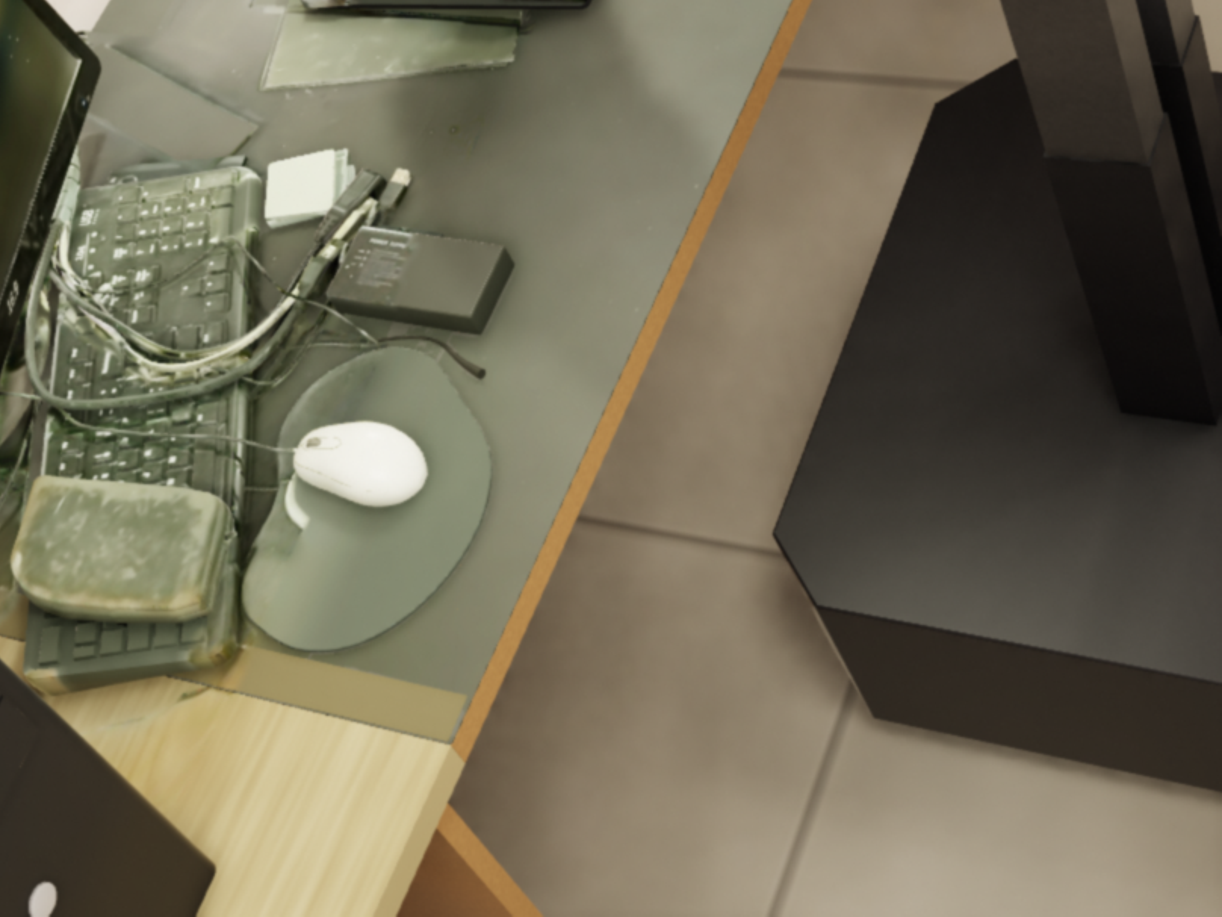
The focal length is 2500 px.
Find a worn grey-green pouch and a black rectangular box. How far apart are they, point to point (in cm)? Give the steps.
Worn grey-green pouch: at (161, 554), depth ~ 168.5 cm
Black rectangular box: at (393, 288), depth ~ 178.4 cm
Gap across the image ~ 23.8 cm
Depth gap = 178.4 - 168.5 = 9.9 cm
Total distance = sqrt(gap across the image**2 + depth gap**2) = sqrt(23.8**2 + 9.9**2) = 25.8 cm
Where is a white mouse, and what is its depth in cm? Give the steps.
Location: (384, 459)
Edge pixels: (346, 499), (377, 422)
Span in the image = sqrt((377 - 346)**2 + (499 - 422)**2) = 83 px
True span ~ 5.6 cm
Depth = focal length * true span / span in the image = 2500 * 5.6 / 83 = 168.7 cm
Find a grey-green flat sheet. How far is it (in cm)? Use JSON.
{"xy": [422, 47], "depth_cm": 194.7}
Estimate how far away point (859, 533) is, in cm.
214.1
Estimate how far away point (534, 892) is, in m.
2.34
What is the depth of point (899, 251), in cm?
229.8
